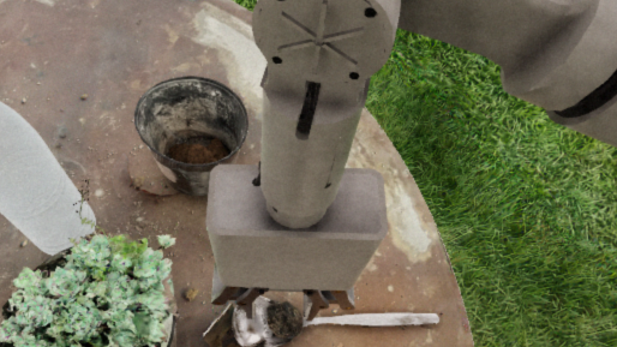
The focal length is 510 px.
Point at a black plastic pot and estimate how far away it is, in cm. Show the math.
Location: (175, 107)
Edges: (153, 156), (242, 102)
Span in the image = √((242 - 153)² + (156 - 102)²) = 104 px
True span ≈ 11.2 cm
Depth = focal length × true span / span in the image = 510 × 11.2 / 104 = 54.9 cm
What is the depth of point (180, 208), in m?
0.58
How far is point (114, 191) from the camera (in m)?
0.59
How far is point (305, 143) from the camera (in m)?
0.20
